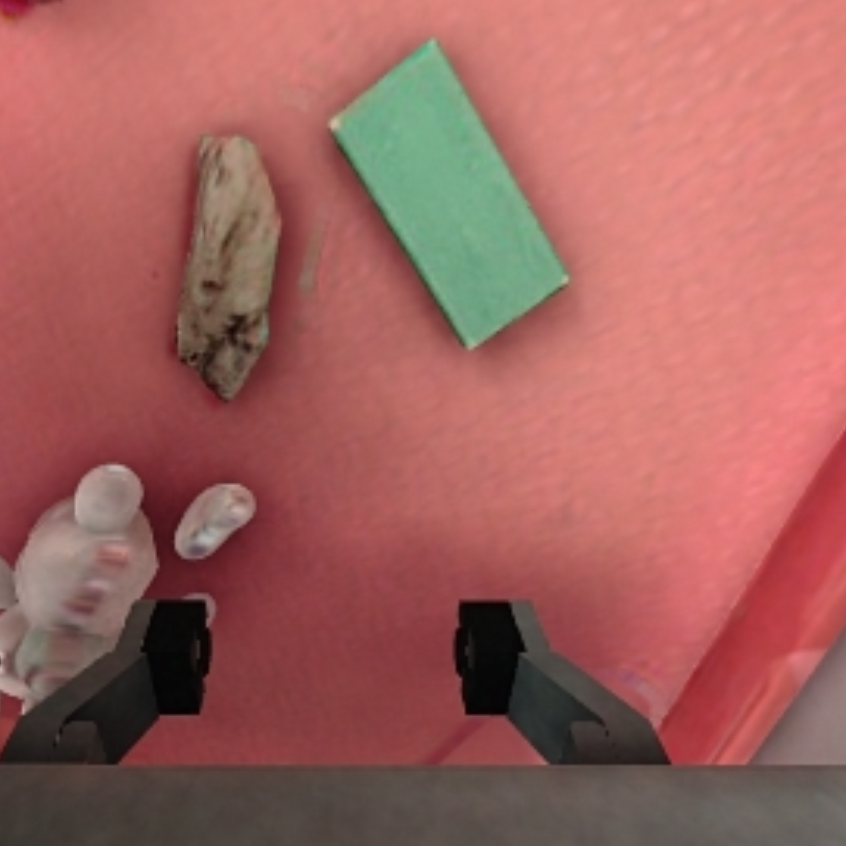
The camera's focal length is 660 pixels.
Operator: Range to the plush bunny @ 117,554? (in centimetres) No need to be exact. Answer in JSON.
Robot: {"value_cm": 17}
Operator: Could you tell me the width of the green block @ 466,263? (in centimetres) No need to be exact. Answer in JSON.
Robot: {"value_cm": 3}
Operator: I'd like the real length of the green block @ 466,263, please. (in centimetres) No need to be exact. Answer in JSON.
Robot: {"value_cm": 6}
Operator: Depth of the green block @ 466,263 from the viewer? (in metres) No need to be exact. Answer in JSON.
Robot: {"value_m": 0.16}
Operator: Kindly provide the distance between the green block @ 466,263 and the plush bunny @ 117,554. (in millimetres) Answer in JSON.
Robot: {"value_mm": 113}
